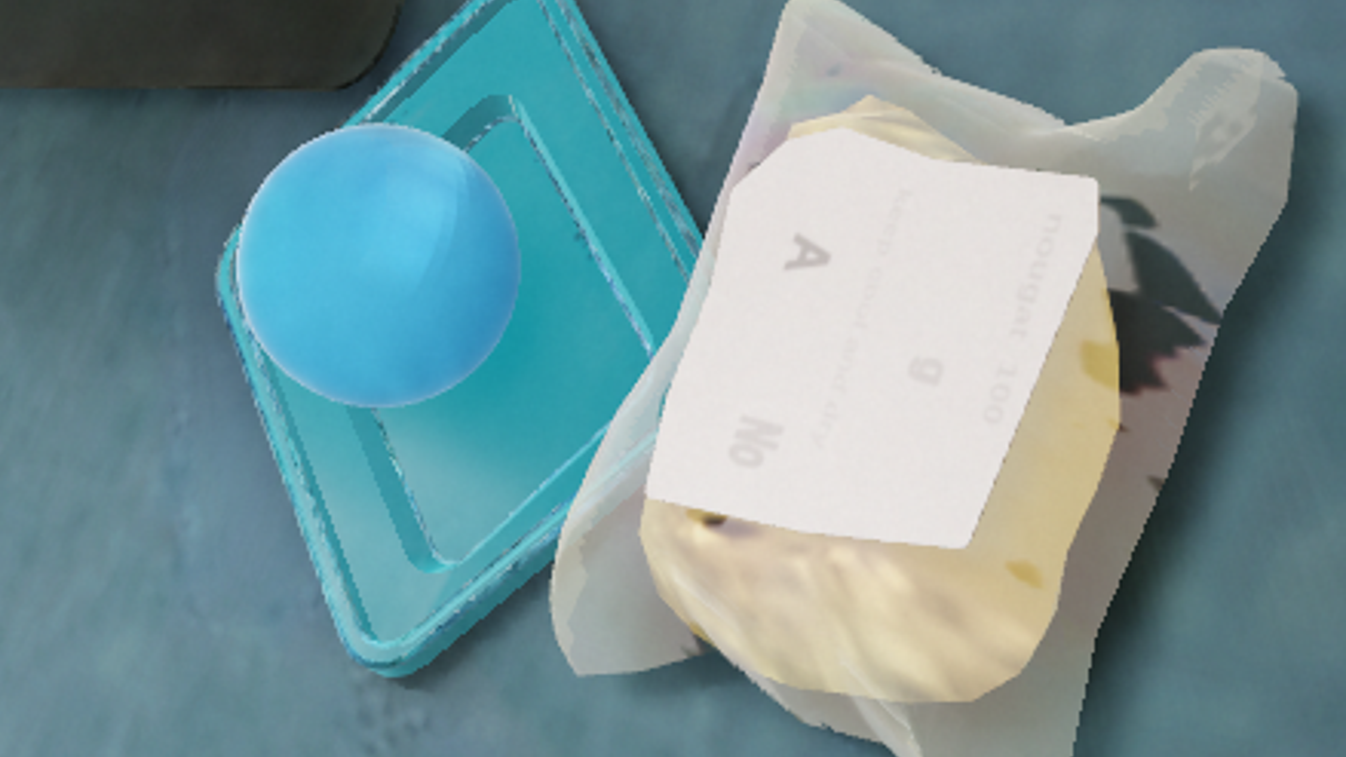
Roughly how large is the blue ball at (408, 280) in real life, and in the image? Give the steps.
Real span ≈ 6.2 cm
Endpoints: (252, 202), (505, 329)
Span in the image = √((505 − 252)² + (329 − 202)²) = 283 px
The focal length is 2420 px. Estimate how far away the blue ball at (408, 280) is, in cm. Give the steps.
Depth = focal length × real span ÷ span in the image = 2420 × 6.2 ÷ 283 = 53.0 cm
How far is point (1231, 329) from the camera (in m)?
0.425
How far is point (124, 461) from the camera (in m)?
0.634
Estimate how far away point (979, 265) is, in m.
0.424
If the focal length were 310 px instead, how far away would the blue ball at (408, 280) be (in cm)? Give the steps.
Depth = focal length × real span ÷ span in the image = 310 × 6.2 ÷ 283 = 6.8 cm
